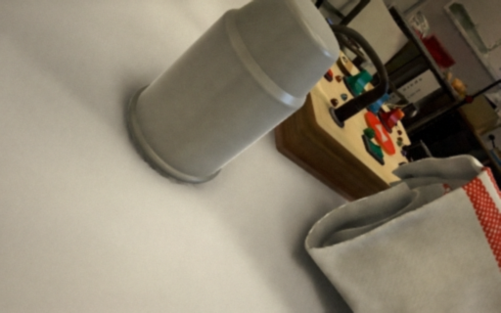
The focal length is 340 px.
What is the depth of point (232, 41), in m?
0.10
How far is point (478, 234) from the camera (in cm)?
13.1
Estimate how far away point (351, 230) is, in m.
0.16
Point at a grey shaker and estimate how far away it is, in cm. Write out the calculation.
Location: (171, 119)
Edges: (149, 161), (318, 9)
Size in pixels = sqrt((318 - 149)^2 + (161 - 9)^2) = 227 px
Physical size: about 7.4 cm
Depth = focal length * physical size / size in pixels = 340 * 7.4 / 227 = 11.1 cm
